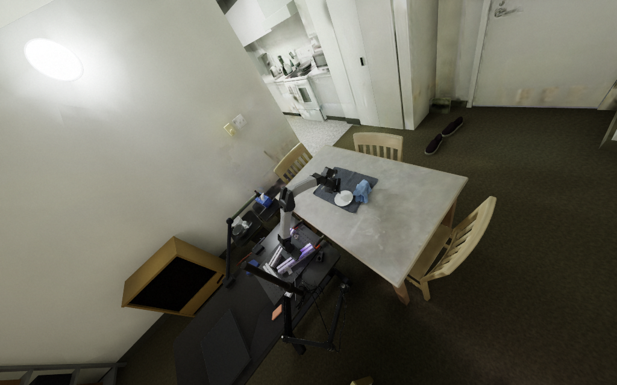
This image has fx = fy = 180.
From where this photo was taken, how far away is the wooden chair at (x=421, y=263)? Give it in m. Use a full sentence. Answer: The depth of the wooden chair at (x=421, y=263) is 1.16 metres.
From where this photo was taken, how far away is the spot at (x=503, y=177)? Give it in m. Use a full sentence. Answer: The depth of the spot at (x=503, y=177) is 1.66 metres.
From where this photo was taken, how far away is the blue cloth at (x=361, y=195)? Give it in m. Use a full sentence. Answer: The depth of the blue cloth at (x=361, y=195) is 1.24 metres.
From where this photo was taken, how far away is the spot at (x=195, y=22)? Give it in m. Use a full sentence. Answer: The depth of the spot at (x=195, y=22) is 1.58 metres.
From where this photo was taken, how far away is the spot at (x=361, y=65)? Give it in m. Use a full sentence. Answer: The depth of the spot at (x=361, y=65) is 2.30 metres.
